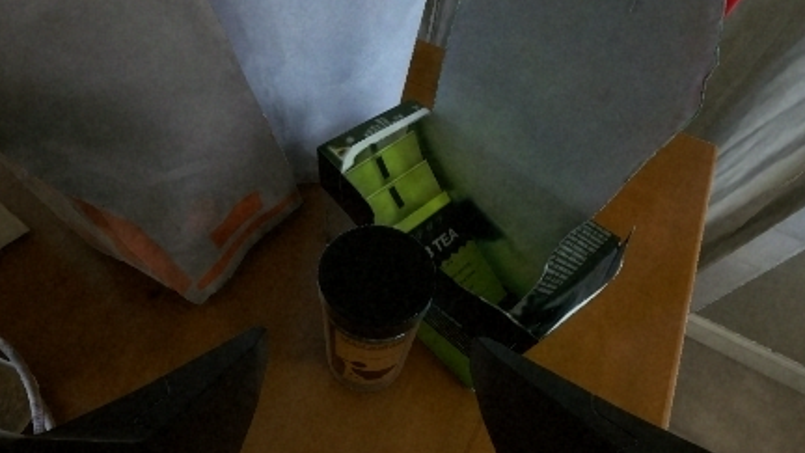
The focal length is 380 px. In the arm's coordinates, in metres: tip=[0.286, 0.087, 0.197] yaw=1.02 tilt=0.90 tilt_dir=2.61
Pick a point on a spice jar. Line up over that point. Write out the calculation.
Spice jar: pixel (364, 373)
Spot straight below the gripper: (357, 422)
Gap right in the picture ≈ 0.001 m
Gap up in the picture ≈ 0.015 m
Picture right, in the arm's axes = (cos(yaw), sin(yaw)) = (cos(1.02), sin(1.02)) = (0.523, 0.852)
Picture up, in the arm's axes = (-sin(yaw), cos(yaw)) = (-0.852, 0.523)
Move = gap right * picture right + gap up * picture up = 0.001 * (0.523, 0.852) + 0.015 * (-0.852, 0.523) = (-0.012, 0.009) m
Goal = tip + move = (0.286, 0.087) + (-0.012, 0.009) = (0.274, 0.096) m
Length of the move = sqrt((-0.012)^2 + 0.009^2) = 0.015 m
Lined up before the move (within 0.02 m)? 0.015 < 0.02, so yes
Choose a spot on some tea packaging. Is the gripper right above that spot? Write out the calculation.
Tea packaging: pixel (407, 150)
Spot straight below the gripper: (357, 422)
Gap right in the picture ≈ 0.024 m
Gap up in the picture ≈ 0.143 m
Picture right, in the arm's axes = (cos(yaw), sin(yaw)) = (cos(1.02), sin(1.02)) = (0.523, 0.852)
Picture up, in the arm's axes = (-sin(yaw), cos(yaw)) = (-0.852, 0.523)
Move = gap right * picture right + gap up * picture up = 0.024 * (0.523, 0.852) + 0.143 * (-0.852, 0.523) = (-0.109, 0.095) m
Goal = tip + move = (0.286, 0.087) + (-0.109, 0.095) = (0.177, 0.182) m
Length of the move = sqrt((-0.109)^2 + 0.095^2) = 0.145 m
Lined up (within 0.02 m)? 0.145 >= 0.02, so no
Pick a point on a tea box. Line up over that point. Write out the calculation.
Tea box: pixel (559, 68)
Spot straight below the gripper: (357, 422)
Gap right in the picture ≈ 0.069 m
Gap up in the picture ≈ 0.102 m
Picture right, in the arm's axes = (cos(yaw), sin(yaw)) = (cos(1.02), sin(1.02)) = (0.523, 0.852)
Picture up, in the arm's axes = (-sin(yaw), cos(yaw)) = (-0.852, 0.523)
Move = gap right * picture right + gap up * picture up = 0.069 * (0.523, 0.852) + 0.102 * (-0.852, 0.523) = (-0.051, 0.112) m
Goal = tip + move = (0.286, 0.087) + (-0.051, 0.112) = (0.235, 0.199) m
Length of the move = sqrt((-0.051)^2 + 0.112^2) = 0.123 m
Lined up before the move (within 0.02 m)? 0.123 >= 0.02, so no
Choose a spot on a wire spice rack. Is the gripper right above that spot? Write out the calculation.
Wire spice rack: pixel (41, 422)
Spot straight below the gripper: (357, 422)
Gap right in the picture ≈ -0.125 m
Gap up in the picture ≈ -0.013 m
Picture right, in the arm's axes = (cos(yaw), sin(yaw)) = (cos(1.02), sin(1.02)) = (0.523, 0.852)
Picture up, in the arm's axes = (-sin(yaw), cos(yaw)) = (-0.852, 0.523)
Move = gap right * picture right + gap up * picture up = -0.125 * (0.523, 0.852) + (-0.013) * (-0.852, 0.523) = (-0.054, -0.113) m
Goal = tip + move = (0.286, 0.087) + (-0.054, -0.113) = (0.232, -0.026) m
Length of the move = sqrt((-0.054)^2 + (-0.113)^2) = 0.125 m
Lined up (within 0.02 m)? 0.125 >= 0.02, so no
